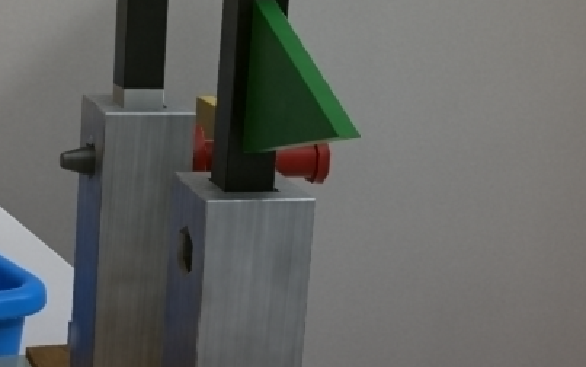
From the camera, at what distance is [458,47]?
113.7 centimetres

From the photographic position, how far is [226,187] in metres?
0.283

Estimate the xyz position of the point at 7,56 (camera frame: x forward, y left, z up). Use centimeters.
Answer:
(100.1, 17.4, 7.8)

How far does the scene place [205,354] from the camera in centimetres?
28.4

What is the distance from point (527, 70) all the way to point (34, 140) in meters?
0.364

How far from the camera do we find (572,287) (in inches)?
48.57

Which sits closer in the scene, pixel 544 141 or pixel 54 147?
pixel 54 147

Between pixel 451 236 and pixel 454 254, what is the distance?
0.014m

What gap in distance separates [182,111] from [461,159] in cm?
82.7

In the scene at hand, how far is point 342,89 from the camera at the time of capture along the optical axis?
110.6 centimetres

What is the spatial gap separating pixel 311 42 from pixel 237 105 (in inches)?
31.98

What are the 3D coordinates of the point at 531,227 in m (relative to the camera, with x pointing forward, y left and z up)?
(1.203, -0.177, -0.033)

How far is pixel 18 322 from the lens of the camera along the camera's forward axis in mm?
554

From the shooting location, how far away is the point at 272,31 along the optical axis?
0.267 m

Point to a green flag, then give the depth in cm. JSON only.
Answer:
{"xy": [266, 117], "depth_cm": 27.0}

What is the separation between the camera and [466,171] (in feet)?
3.825

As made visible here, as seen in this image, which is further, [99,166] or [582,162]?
[582,162]

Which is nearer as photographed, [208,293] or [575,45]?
[208,293]
